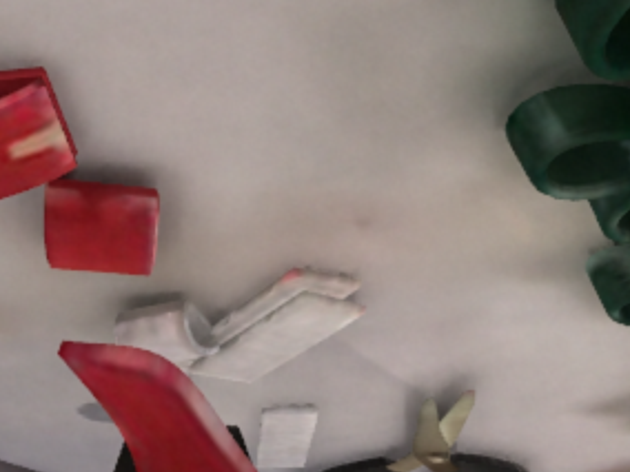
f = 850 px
Does the camera see the point at (404, 468) at a greater distance than the point at (231, 442)? Yes or no?
Yes.
Do you think the point at (80, 193) or the point at (149, 424) is closer to the camera?
The point at (149, 424).
Looking at this photo, would you say the point at (620, 233) is nearer to the camera than the point at (171, 373)? Yes or no?
No.
So how far away from us is the point at (564, 162) in this picture?
126 millimetres.
I need the actual distance from the point at (171, 373) to the point at (231, 442), not the on-screen one.
11 millimetres.
